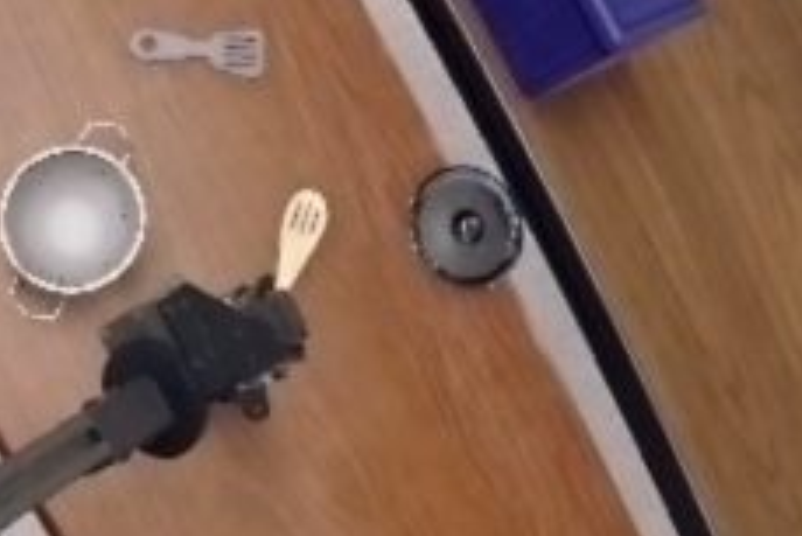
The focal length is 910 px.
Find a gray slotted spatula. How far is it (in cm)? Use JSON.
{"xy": [173, 47], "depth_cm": 60.8}
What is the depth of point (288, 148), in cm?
64.6
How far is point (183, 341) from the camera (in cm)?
36.6
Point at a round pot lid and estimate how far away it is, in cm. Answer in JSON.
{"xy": [485, 229], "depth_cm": 70.4}
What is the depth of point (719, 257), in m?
0.682
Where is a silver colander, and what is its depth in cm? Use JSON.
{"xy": [50, 229], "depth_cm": 56.7}
